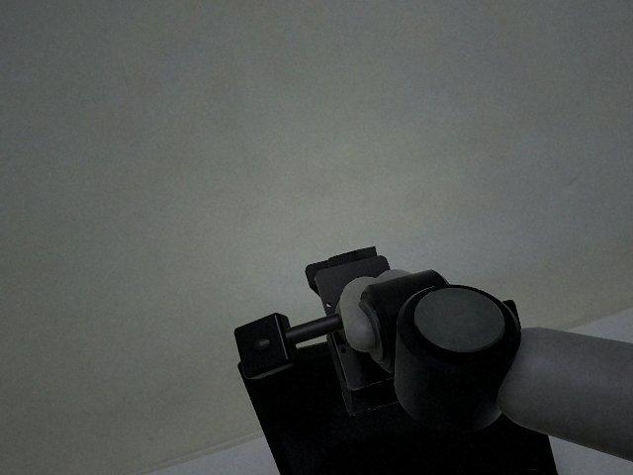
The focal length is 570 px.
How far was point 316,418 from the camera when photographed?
0.657 meters

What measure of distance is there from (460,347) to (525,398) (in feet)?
0.134

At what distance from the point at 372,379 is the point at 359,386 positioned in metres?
0.012

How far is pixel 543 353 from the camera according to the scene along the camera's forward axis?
0.934ft

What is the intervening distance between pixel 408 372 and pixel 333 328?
149mm

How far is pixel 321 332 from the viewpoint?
0.446m

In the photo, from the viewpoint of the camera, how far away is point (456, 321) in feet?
0.974

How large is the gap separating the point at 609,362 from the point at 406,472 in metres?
0.442

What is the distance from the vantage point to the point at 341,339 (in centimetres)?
46.5

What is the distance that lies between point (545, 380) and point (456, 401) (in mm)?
44

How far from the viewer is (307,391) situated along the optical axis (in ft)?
2.128

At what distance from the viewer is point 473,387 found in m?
0.284

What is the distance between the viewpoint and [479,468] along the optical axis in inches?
25.49

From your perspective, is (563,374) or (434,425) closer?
(563,374)

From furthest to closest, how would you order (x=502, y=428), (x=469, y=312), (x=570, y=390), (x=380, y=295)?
(x=502, y=428) > (x=380, y=295) > (x=469, y=312) > (x=570, y=390)

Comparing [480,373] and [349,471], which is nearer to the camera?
[480,373]

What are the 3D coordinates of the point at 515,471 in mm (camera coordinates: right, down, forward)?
(223, 262, 642)

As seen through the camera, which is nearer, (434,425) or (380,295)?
(434,425)

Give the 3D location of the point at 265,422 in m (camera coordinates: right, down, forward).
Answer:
(-0.059, 0.215, 0.669)

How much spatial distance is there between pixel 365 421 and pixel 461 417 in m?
0.369

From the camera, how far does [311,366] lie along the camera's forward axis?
0.638 metres

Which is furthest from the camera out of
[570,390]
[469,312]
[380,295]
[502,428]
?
[502,428]

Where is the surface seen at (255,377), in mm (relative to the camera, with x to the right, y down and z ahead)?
(-48, 110, 450)
